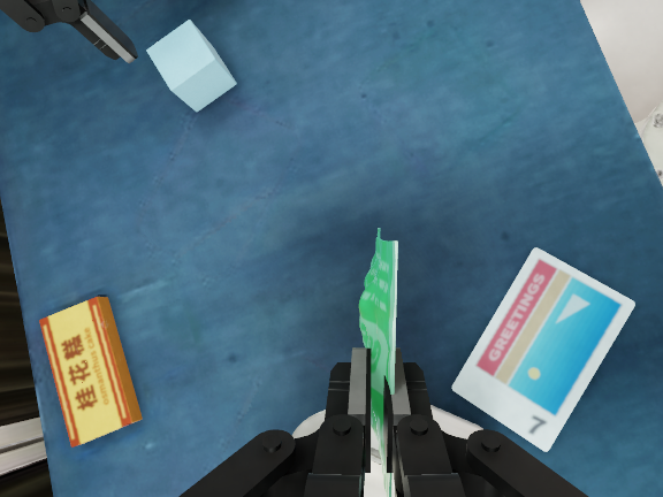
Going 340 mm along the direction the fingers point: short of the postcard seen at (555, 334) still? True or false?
False
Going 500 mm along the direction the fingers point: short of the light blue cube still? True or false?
False
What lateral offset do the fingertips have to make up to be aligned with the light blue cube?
Left 164 mm
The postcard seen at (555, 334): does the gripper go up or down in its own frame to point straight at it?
Down
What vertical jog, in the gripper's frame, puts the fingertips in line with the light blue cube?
Up 98 mm
